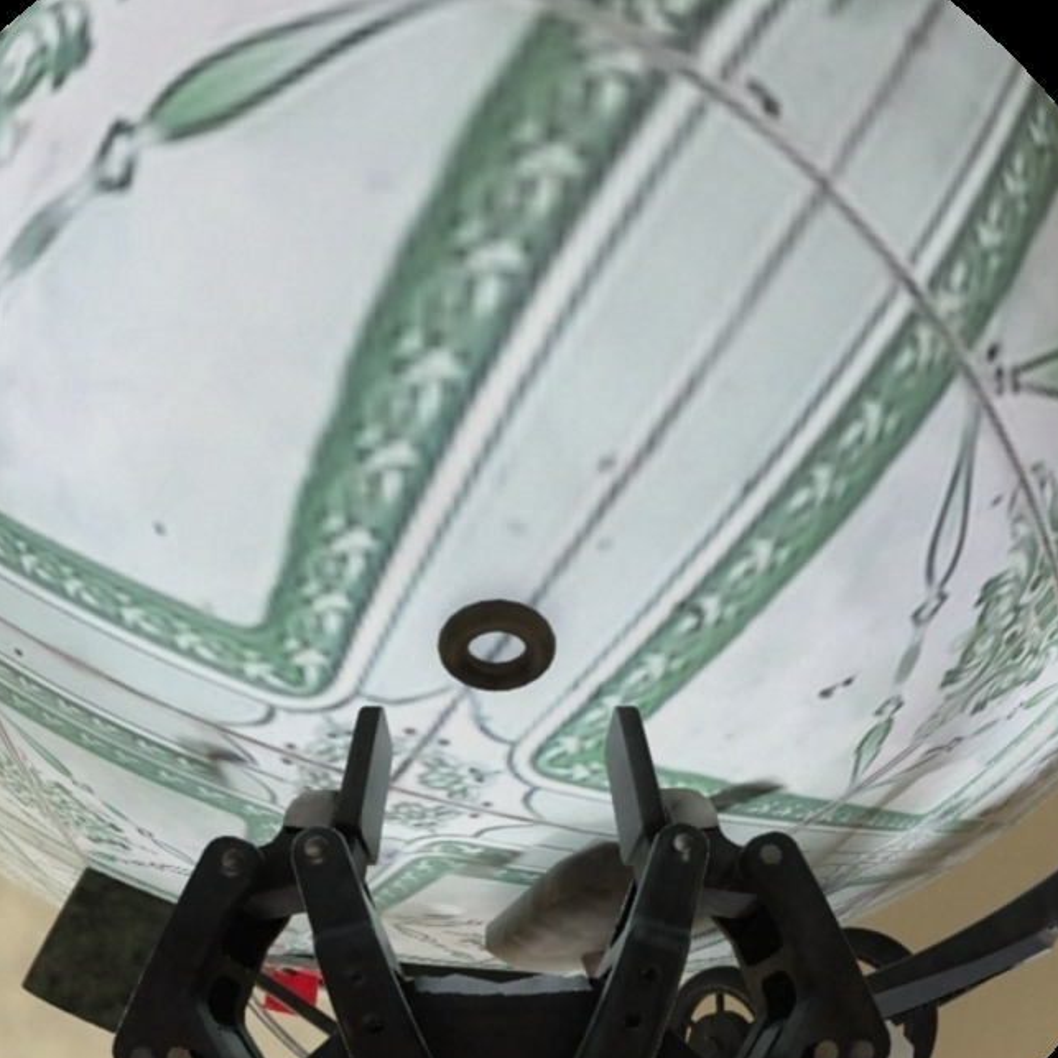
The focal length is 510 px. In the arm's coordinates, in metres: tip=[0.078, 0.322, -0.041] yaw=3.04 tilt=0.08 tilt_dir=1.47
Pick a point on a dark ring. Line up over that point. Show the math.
Dark ring: at (482, 675)
Where the gripper would land: (498, 632)
Offset right in the image ≈ -0.005 m
Offset up in the image ≈ -0.021 m
Image right, in the arm's axes = (cos(yaw), sin(yaw)) = (cos(3.04), sin(3.04)) = (-0.995, 0.101)
Image up, in the arm's axes = (-sin(yaw), cos(yaw)) = (-0.101, -0.995)
Move = offset right * image right + offset up * image up = -0.005 * (-0.995, 0.101) + (-0.021) * (-0.101, -0.995) = (0.007, 0.020) m
Goal = tip + move = (0.078, 0.322) + (0.007, 0.020) = (0.085, 0.342) m
Distance to move = sqrt(0.007^2 + 0.020^2) = 0.021 m
Lined up to begin with (within 0.02 m)? 0.021 >= 0.02, so no
